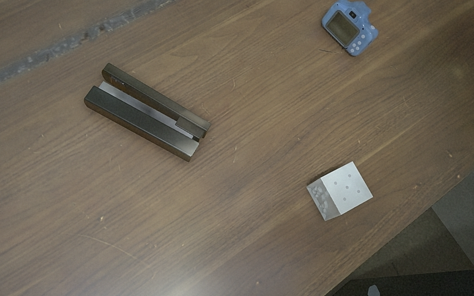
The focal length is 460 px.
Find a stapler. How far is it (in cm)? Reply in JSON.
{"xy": [154, 125], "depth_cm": 58.8}
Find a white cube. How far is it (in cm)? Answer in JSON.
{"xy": [341, 183], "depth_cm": 59.7}
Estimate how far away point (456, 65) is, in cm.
76.5
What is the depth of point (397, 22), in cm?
76.5
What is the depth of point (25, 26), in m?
0.623
